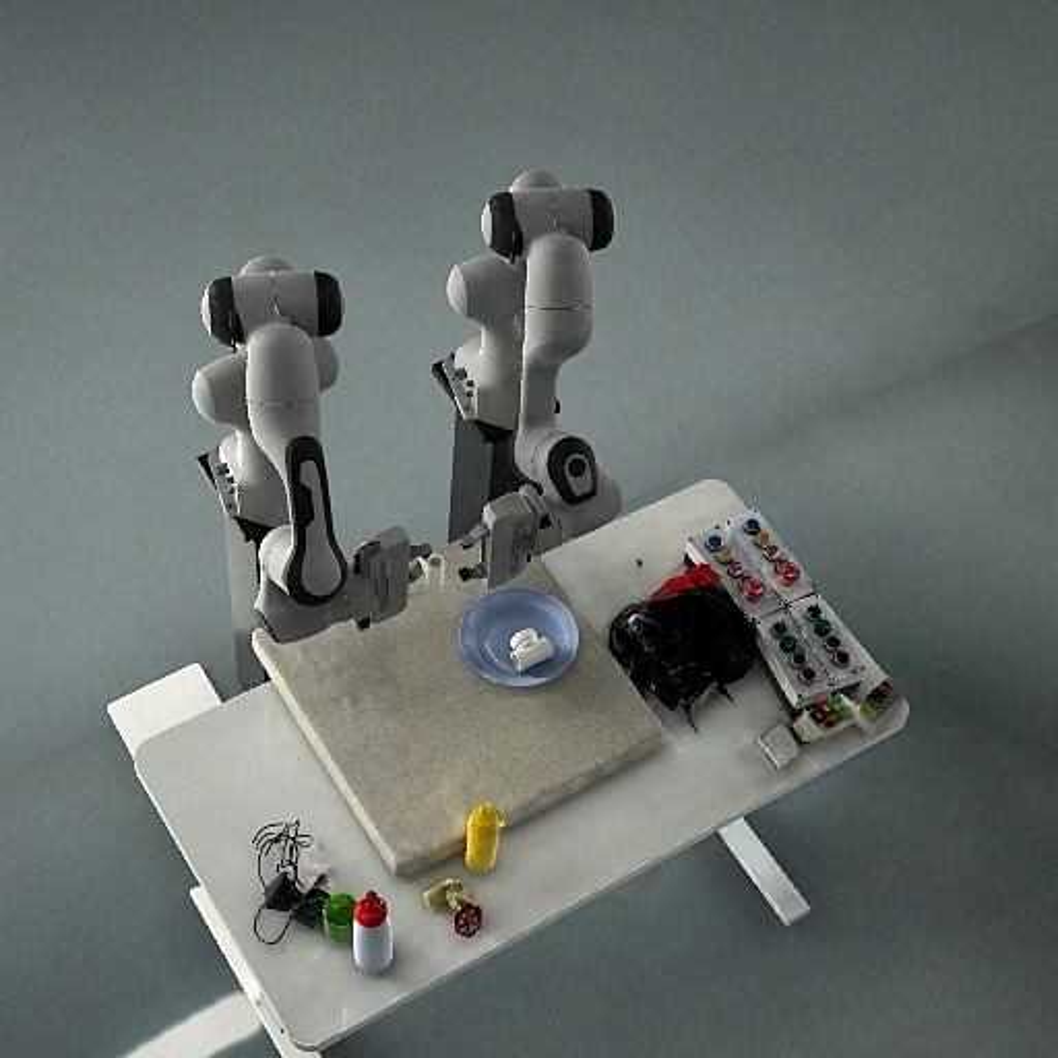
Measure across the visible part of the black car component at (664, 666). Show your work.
Actual size ≈ 9.7 cm
Opposite edges: (643, 685), (685, 649)
Apparent size = √((685 − 643)² + (685 − 649)²) = 55 px
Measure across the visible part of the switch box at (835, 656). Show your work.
Actual size ≈ 18.4 cm
Opposite edges: (805, 597), (854, 692)
Apparent size = √((854 − 805)² + (692 − 597)²) = 107 px
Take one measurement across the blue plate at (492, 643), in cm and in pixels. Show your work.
Actual size ≈ 19.8 cm
Opposite edges: (461, 636), (578, 636)
Apparent size = 578 − 461 = 117 px
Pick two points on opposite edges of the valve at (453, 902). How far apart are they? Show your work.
Actual size ≈ 9.6 cm
Opposite edges: (436, 885), (479, 928)
Apparent size = √((479 − 436)² + (928 − 885)²) = 61 px
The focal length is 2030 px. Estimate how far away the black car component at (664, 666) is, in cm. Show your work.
Distance from the camera = focal length × actual size ÷ apparent size = 2030 × 9.7 ÷ 55 = 358.0 cm
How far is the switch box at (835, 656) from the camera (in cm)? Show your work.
Distance from the camera = focal length × actual size ÷ apparent size = 2030 × 18.4 ÷ 107 = 349.1 cm
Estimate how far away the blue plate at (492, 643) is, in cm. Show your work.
Distance from the camera = focal length × actual size ÷ apparent size = 2030 × 19.8 ÷ 117 = 343.5 cm
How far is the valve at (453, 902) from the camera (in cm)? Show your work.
Distance from the camera = focal length × actual size ÷ apparent size = 2030 × 9.6 ÷ 61 = 319.5 cm
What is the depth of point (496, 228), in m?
3.273
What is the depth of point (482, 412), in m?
3.856
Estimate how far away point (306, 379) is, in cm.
307.6
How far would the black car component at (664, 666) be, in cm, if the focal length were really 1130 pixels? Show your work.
Distance from the camera = focal length × actual size ÷ apparent size = 1130 × 9.7 ÷ 55 = 199.3 cm
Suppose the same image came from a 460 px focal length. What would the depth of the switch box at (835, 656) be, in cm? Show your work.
Distance from the camera = focal length × actual size ÷ apparent size = 460 × 18.4 ÷ 107 = 79.1 cm
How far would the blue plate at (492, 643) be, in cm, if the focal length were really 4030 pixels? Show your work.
Distance from the camera = focal length × actual size ÷ apparent size = 4030 × 19.8 ÷ 117 = 682.0 cm
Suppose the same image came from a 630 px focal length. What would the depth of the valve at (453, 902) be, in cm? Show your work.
Distance from the camera = focal length × actual size ÷ apparent size = 630 × 9.6 ÷ 61 = 99.1 cm
